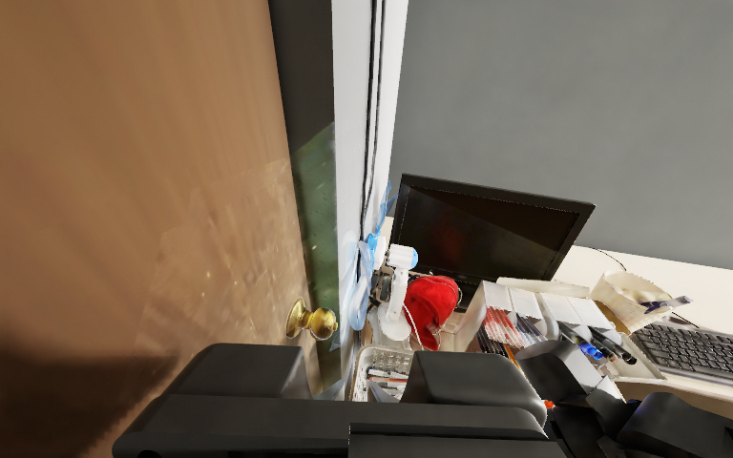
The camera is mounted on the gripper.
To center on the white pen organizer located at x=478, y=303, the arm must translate right.
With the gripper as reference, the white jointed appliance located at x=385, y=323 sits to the right.
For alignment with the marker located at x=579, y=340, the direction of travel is right.
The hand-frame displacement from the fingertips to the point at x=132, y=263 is 12.3 centimeters left, 7.5 centimeters up and 1.1 centimeters forward.
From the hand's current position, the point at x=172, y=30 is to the left.
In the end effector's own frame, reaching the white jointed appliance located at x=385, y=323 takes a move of 4.8 centimeters right, 22.5 centimeters down and 33.5 centimeters forward.
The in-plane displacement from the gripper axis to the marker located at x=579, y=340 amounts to 35.3 centimeters right and 15.1 centimeters down.
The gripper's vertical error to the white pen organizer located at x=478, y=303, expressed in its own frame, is 14.8 centimeters down.
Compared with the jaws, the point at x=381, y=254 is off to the right.
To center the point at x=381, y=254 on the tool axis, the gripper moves 3.6 centimeters right and 5.5 centimeters down.
